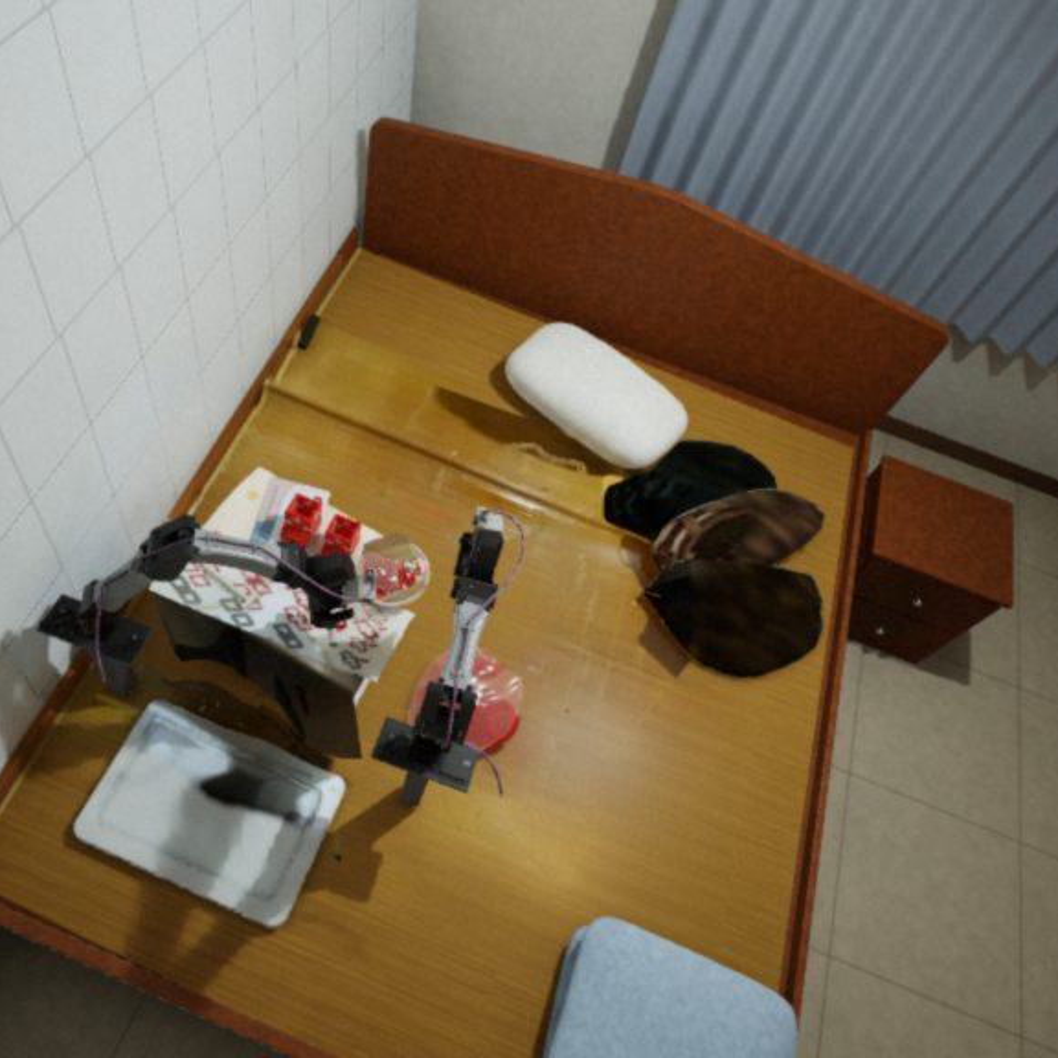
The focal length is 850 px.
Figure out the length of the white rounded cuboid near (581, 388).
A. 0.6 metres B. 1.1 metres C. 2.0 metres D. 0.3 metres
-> A
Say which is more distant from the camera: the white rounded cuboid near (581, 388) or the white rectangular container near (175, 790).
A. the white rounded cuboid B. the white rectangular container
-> A
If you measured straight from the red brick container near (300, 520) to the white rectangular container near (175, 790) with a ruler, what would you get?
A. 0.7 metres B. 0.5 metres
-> A
